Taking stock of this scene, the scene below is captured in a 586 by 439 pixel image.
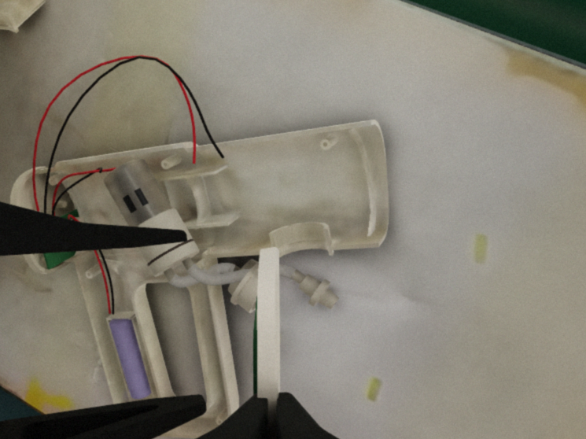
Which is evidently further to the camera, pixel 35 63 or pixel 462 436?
pixel 35 63

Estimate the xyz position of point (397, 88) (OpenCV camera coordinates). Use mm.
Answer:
(50, -62, 315)

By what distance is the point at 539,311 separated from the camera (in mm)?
318

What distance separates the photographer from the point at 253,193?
1.167 ft

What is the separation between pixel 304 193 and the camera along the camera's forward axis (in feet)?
1.130

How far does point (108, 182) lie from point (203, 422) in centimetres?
16.7

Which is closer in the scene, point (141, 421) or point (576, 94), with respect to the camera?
point (141, 421)

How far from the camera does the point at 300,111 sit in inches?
13.26

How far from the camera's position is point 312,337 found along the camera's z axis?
1.214 ft

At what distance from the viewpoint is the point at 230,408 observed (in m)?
0.385

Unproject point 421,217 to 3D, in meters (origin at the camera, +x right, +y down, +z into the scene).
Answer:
(0.064, -0.001, 0.327)

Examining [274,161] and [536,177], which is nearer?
[536,177]

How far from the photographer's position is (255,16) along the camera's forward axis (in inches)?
13.09

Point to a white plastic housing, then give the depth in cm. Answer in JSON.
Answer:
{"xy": [339, 203], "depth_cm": 33.9}

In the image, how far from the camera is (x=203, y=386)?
41.0 cm

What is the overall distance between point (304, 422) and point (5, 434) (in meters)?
0.138

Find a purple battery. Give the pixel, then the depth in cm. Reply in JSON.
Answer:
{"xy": [133, 359], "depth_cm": 40.0}

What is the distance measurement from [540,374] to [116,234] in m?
0.228

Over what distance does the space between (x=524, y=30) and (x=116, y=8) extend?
21.2 cm
